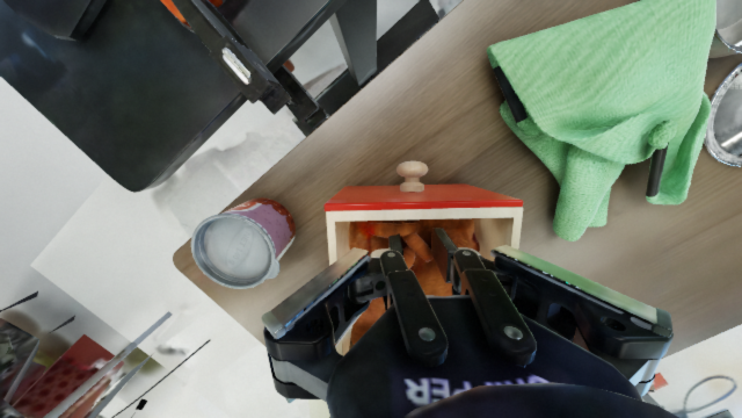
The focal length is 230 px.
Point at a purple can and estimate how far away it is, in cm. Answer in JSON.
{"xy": [277, 225], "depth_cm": 19.8}
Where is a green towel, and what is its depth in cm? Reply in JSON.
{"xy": [601, 70], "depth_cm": 14.9}
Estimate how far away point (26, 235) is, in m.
1.061
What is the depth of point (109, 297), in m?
1.147
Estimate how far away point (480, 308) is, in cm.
8.0
